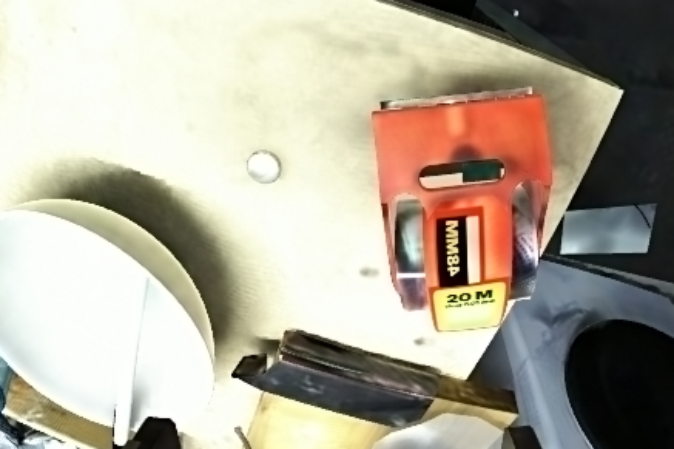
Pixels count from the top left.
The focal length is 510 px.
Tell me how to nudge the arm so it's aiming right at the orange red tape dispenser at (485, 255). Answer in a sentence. Centering the claw on the orange red tape dispenser means moving it 1.8 inches right and 1.2 inches up.
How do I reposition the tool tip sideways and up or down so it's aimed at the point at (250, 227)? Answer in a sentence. The gripper is lined up with the point at (250, 227) once it moves 2.0 inches left and 0.9 inches up.
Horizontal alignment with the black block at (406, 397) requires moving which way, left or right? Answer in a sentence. To reach the black block, the hand has to go right.
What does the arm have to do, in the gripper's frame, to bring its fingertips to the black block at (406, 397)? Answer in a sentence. Measured from the fingertips in the gripper frame, the black block at (406, 397) lies 1.0 inches right, 2.8 inches down and 5.1 inches forward.
